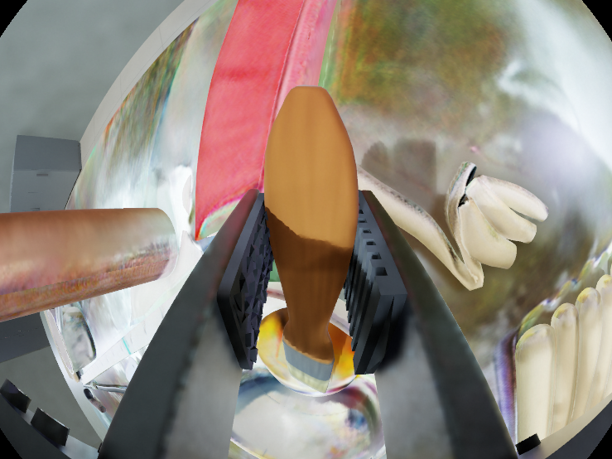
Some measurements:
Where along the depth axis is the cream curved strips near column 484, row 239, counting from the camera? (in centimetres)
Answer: 12.3 cm
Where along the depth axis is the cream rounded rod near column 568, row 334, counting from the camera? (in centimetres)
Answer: 9.7 cm
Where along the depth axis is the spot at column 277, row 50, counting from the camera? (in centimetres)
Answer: 14.3 cm
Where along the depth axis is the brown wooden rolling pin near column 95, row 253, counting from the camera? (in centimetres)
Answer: 14.6 cm
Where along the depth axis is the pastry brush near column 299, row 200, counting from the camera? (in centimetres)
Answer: 5.0 cm
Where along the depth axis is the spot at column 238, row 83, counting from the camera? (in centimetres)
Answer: 15.1 cm
